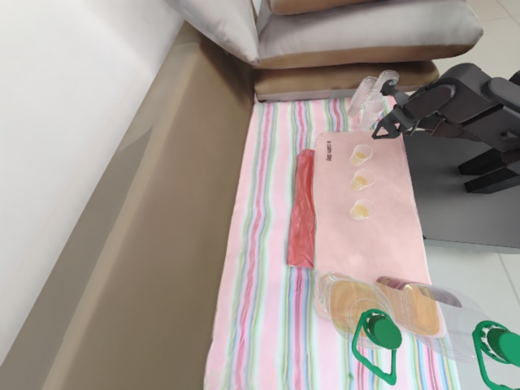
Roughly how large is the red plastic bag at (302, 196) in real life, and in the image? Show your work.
Actual span: about 47.6 cm
Opposite edges: (299, 267), (305, 148)
Span in the image = sqrt((305 - 299)^2 + (267 - 148)^2) = 119 px
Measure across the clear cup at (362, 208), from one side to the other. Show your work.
Actual span: about 7.2 cm
Opposite edges: (360, 199), (364, 218)
Span in the image = sqrt((364 - 360)^2 + (218 - 199)^2) = 19 px
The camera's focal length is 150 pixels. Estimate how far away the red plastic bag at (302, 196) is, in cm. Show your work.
Depth = focal length * actual span / span in the image = 150 * 47.6 / 119 = 60.0 cm
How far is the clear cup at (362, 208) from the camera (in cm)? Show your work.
Depth = focal length * actual span / span in the image = 150 * 7.2 / 19 = 56.8 cm
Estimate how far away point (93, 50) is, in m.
0.415
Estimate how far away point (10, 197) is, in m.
0.304
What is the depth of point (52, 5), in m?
0.342
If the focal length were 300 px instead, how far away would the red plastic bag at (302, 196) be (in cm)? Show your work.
Depth = focal length * actual span / span in the image = 300 * 47.6 / 119 = 120.0 cm
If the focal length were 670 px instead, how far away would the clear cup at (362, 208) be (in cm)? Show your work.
Depth = focal length * actual span / span in the image = 670 * 7.2 / 19 = 253.9 cm
